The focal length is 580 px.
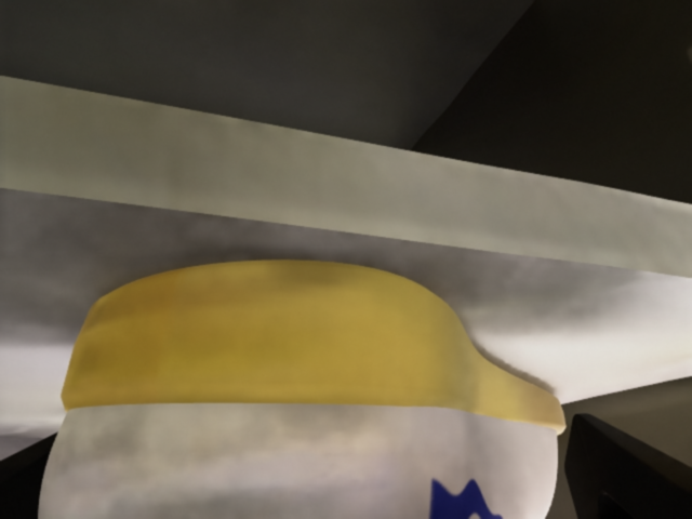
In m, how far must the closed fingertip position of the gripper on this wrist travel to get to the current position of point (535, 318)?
0.047

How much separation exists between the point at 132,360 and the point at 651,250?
82mm

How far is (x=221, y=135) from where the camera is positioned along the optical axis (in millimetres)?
74

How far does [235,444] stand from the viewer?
6.9 cm

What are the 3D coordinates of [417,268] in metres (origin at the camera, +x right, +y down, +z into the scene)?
(0.011, 0.001, 0.089)

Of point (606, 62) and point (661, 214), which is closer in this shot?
point (661, 214)

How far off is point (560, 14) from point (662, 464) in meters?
0.246

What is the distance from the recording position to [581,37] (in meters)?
0.259

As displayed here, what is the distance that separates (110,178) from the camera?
0.068 meters

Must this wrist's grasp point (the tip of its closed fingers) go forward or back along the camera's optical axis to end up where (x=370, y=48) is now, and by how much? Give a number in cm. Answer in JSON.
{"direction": "forward", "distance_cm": 21.1}

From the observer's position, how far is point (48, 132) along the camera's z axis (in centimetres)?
6.7

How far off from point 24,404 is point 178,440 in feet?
0.558

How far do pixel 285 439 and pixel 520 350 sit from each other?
3.60 inches

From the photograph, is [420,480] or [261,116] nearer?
[420,480]

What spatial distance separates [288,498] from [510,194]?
0.177 ft

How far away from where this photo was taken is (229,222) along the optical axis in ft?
0.238

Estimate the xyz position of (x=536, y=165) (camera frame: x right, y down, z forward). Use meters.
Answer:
(0.092, -0.045, 0.279)

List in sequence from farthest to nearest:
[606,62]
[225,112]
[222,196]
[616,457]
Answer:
1. [225,112]
2. [606,62]
3. [616,457]
4. [222,196]

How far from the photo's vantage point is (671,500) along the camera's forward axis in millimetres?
78

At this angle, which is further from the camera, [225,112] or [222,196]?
[225,112]

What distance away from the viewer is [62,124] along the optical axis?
6.8 cm

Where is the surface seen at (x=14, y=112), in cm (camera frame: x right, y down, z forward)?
(-3.8, -1.7, 6.6)

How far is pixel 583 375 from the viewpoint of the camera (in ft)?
0.599

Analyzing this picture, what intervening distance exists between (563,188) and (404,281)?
31 millimetres

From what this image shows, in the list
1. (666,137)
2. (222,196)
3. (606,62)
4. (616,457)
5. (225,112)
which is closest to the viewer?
(222,196)

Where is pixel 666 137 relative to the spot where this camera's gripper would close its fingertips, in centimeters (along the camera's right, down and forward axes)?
(11.8, -8.0, 9.6)

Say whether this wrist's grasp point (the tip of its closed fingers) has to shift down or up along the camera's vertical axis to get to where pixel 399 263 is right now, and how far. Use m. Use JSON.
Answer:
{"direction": "up", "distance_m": 0.035}
